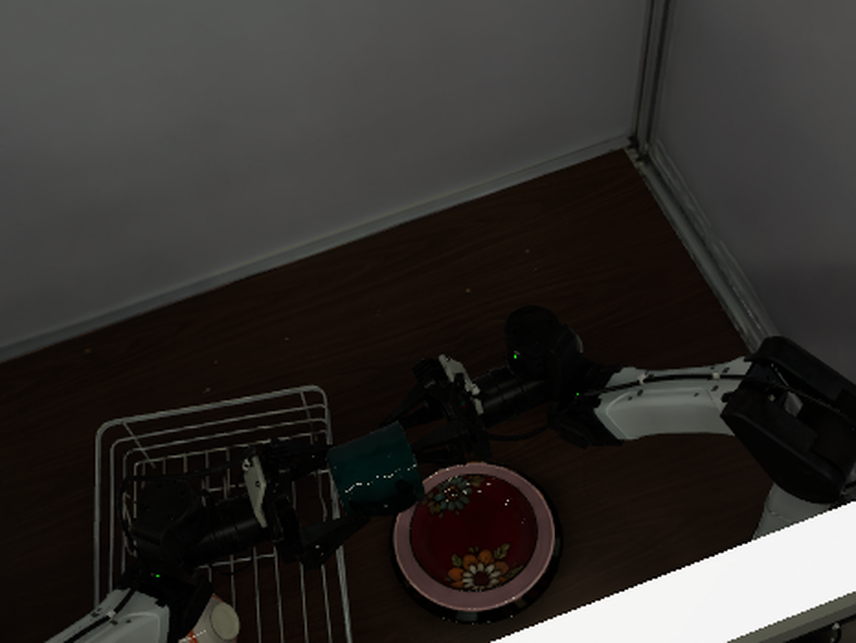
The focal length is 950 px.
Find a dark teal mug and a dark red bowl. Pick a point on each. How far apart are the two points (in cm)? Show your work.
Dark teal mug: pixel (371, 485), depth ≈ 98.1 cm
Dark red bowl: pixel (474, 541), depth ≈ 119.4 cm
Gap in the image plane ≈ 14.1 cm
Depth gap = 119.4 - 98.1 = 21.3 cm
Total distance = √(gap in the image plane² + depth gap²) = √(14.1² + 21.3²) = 25.5 cm
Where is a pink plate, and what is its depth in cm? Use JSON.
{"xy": [520, 583], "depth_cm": 116.3}
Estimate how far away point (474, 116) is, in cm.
142.3
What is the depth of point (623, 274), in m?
1.418
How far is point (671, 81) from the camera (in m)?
1.437
